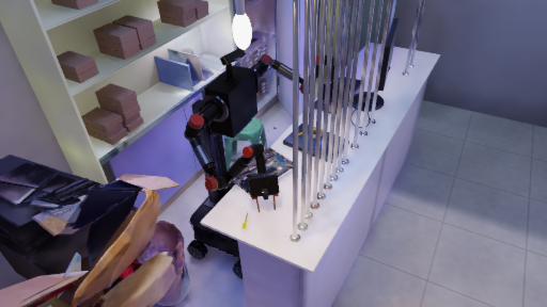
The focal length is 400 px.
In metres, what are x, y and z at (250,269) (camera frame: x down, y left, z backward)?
(0.584, 0.116, -1.996)

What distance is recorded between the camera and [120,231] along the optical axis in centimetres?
221.1

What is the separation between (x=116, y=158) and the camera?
2.705m

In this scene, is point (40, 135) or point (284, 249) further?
point (40, 135)

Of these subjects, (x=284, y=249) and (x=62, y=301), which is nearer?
(x=284, y=249)

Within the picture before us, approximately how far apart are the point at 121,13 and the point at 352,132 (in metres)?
1.838

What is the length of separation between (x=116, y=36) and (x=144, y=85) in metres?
0.767

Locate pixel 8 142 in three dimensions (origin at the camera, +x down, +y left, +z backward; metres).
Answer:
(-0.069, 1.626, -2.425)

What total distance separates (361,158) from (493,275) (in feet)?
4.797

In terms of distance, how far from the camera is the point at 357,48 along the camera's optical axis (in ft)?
5.891

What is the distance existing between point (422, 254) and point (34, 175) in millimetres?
2622

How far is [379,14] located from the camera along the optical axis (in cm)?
196.1

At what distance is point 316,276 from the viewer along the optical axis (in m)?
2.022

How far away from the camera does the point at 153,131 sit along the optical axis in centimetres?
293.9

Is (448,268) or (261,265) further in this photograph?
(448,268)

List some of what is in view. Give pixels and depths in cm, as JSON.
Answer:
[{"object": "cardboard sheet", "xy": [136, 293], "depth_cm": 216.5}, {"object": "blue upright panel", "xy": [182, 70], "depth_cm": 314.0}, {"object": "dark flat panel", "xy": [113, 184], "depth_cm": 221.7}, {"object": "monitor", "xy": [386, 60], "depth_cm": 229.8}, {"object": "metal bars", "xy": [328, 186], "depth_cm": 207.5}]

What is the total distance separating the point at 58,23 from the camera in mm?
2085

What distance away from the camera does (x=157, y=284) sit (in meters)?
2.235
